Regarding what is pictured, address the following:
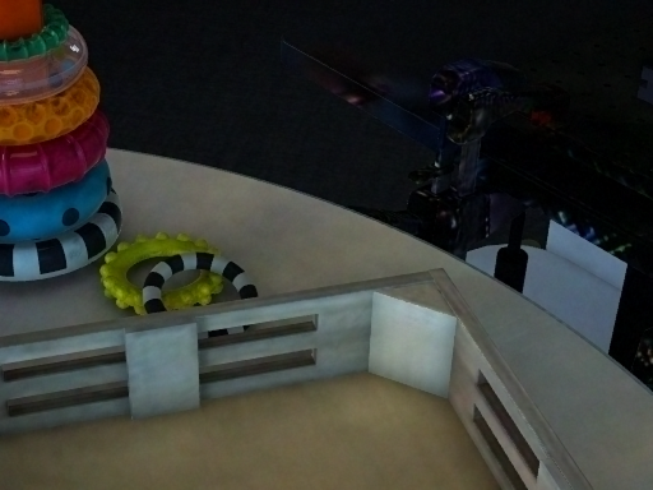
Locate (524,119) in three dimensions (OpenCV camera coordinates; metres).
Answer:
(0.141, -0.089, 0.853)

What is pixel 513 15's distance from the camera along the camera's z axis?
103.6cm

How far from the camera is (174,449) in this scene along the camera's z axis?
541mm

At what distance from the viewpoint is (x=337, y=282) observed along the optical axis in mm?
661

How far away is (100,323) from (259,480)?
0.326ft

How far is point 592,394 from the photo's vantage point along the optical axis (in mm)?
589

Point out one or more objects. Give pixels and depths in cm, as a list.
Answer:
- clear ring [35,70]: 59.3 cm
- striped ring [205,263]: 63.8 cm
- yellow green ring [134,295]: 62.7 cm

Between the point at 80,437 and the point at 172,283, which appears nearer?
the point at 80,437

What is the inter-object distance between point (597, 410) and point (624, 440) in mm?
23

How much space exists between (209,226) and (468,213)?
0.718 ft

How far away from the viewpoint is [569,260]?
179.4 centimetres

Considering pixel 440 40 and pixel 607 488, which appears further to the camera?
pixel 440 40

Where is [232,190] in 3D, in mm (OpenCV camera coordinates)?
(-58, -33, 740)

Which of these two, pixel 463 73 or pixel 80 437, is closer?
pixel 80 437

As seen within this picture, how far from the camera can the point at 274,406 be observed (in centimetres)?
56.7

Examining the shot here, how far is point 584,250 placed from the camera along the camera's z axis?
176.6cm

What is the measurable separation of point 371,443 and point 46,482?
0.476 ft

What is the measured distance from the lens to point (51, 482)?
0.521 metres
